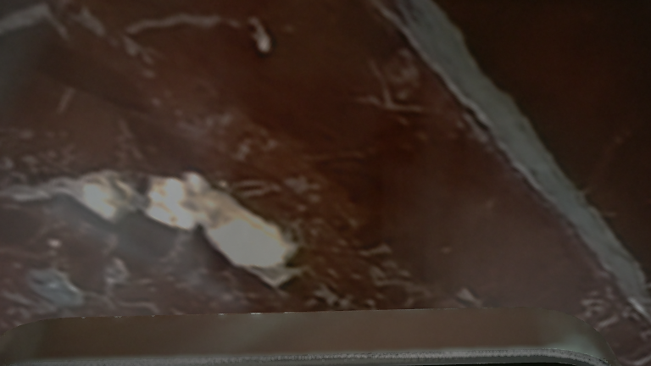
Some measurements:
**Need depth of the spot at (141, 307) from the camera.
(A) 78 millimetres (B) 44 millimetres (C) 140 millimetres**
C

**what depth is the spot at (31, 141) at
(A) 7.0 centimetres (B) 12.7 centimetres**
B

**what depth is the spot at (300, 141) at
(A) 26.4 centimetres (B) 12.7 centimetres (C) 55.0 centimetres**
B

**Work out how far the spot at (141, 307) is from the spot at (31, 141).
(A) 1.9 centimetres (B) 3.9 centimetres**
B

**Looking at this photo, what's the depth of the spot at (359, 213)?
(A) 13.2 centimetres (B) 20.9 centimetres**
A

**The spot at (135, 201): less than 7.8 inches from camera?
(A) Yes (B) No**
A

